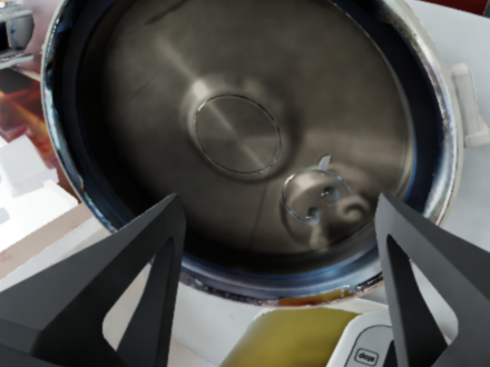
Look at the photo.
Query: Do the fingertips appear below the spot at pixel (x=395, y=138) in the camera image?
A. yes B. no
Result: A
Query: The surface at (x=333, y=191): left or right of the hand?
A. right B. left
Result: A
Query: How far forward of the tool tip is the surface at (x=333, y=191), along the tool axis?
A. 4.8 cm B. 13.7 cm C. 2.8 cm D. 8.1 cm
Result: D
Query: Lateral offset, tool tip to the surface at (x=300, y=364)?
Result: Right: 1.0 cm.
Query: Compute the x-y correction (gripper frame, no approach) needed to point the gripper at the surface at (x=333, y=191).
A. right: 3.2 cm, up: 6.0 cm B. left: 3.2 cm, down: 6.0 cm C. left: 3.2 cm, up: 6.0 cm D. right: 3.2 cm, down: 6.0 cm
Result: D
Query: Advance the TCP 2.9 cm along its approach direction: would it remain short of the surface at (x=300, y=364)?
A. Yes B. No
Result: B
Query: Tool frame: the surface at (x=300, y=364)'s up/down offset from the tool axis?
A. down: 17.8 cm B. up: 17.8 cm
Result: A
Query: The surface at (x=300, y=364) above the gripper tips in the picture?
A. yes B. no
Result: B
